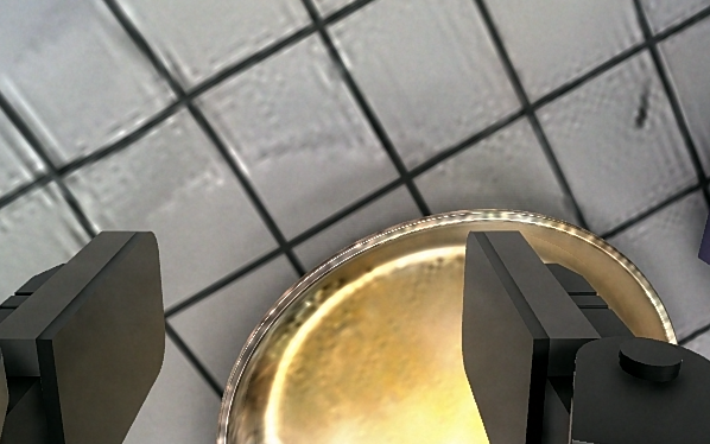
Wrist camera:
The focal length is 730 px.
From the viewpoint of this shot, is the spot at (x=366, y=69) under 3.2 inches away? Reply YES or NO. NO.
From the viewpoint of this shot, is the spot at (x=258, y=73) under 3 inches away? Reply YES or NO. NO.
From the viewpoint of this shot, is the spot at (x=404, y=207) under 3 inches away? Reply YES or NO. NO.
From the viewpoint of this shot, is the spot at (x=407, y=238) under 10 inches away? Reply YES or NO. YES.
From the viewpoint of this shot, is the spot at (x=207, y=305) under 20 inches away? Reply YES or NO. YES.
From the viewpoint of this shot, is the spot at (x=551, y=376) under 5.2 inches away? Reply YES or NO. YES.
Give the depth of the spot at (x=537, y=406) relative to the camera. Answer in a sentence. The distance between the camera and the spot at (x=537, y=406) comes out to 3 inches.
